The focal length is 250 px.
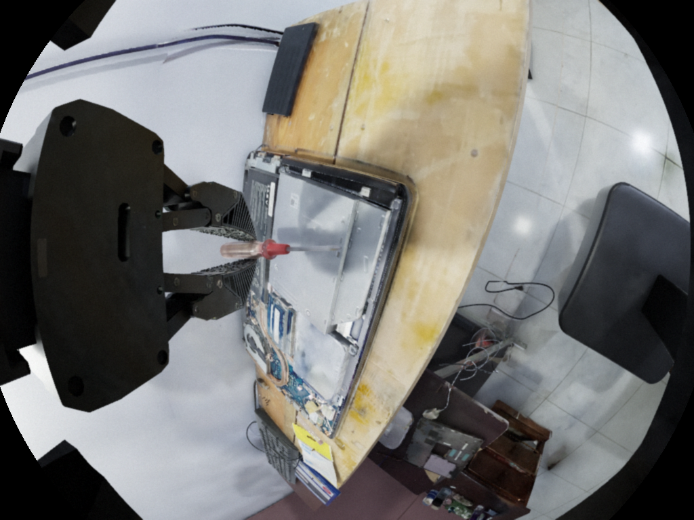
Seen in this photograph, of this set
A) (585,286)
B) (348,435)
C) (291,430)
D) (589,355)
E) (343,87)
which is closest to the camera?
(343,87)

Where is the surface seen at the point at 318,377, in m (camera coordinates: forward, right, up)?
(0.263, -0.032, -0.131)

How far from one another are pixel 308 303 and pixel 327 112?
0.179 metres

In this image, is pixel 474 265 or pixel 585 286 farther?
pixel 585 286

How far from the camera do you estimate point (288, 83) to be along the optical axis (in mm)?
223

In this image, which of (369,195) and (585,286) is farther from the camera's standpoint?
(585,286)

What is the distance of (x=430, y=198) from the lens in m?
0.159

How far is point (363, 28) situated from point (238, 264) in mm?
228

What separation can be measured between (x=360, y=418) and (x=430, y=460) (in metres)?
0.755

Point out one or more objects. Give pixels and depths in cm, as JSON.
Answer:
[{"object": "black keyboard", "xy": [273, 437], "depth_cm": 45.6}, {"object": "black flat slab", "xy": [280, 97], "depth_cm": 23.5}, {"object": "silver optical drive", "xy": [360, 227], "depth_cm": 18.2}, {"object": "dark laptop back cover", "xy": [455, 462], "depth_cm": 63.0}, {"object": "shiny silver hard drive", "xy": [316, 359], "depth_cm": 25.7}]

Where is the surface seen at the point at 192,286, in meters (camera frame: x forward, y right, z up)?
(0.104, -0.072, -0.012)

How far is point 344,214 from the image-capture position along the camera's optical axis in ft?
0.605

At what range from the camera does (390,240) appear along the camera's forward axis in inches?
6.91

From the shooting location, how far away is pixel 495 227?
107.7cm

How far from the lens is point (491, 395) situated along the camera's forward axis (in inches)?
45.78

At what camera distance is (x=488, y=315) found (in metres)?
1.154

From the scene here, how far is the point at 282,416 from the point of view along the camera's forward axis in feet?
1.400

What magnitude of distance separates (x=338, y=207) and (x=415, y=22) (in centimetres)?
16.2
